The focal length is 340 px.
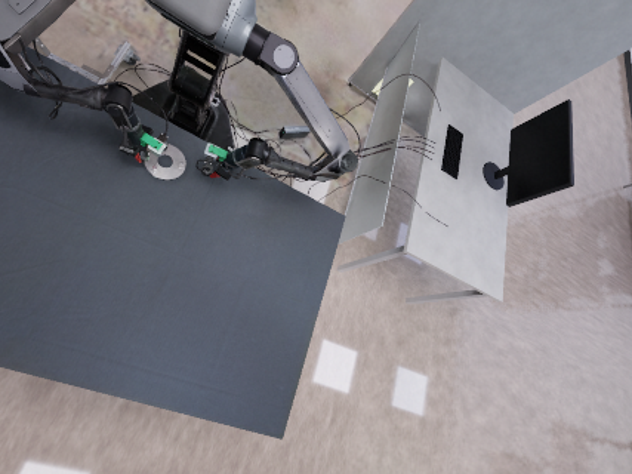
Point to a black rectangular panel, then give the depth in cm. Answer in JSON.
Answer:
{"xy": [455, 142], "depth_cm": 221.8}

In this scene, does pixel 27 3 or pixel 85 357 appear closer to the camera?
pixel 27 3

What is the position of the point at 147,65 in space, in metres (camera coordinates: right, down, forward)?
(-1.091, -1.103, 2.169)

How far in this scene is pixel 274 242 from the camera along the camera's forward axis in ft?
4.32

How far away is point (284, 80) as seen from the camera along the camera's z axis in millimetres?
962

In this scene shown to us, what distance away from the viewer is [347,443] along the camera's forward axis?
2208 millimetres

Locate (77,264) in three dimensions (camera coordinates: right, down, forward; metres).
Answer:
(-0.709, 0.082, 0.989)

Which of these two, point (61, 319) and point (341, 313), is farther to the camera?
point (341, 313)

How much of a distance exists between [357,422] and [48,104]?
2336mm

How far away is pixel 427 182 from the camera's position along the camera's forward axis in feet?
6.63

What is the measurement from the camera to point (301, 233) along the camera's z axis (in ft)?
4.53

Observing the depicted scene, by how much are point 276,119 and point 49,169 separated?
1755mm

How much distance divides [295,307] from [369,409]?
145.1 cm

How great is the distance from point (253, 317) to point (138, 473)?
117.9 cm

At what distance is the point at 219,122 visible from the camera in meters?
1.96

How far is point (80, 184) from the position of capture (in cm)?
104.3

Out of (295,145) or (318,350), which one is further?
(295,145)

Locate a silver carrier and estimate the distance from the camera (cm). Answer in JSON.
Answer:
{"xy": [153, 166], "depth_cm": 113.0}

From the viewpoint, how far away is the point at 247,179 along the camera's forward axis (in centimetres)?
132.5
